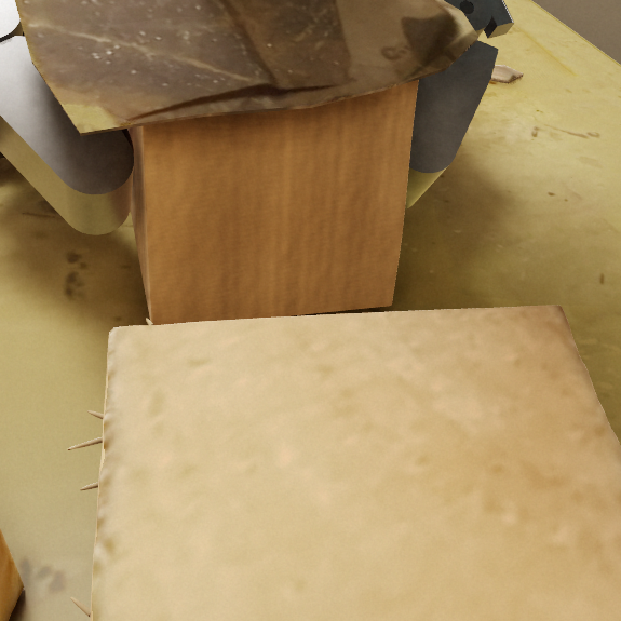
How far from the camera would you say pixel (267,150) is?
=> 22.3 cm
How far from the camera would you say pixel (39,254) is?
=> 27.7 cm
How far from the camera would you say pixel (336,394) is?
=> 13.6 cm
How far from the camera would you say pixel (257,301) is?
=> 25.4 cm
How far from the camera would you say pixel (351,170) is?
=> 23.2 cm
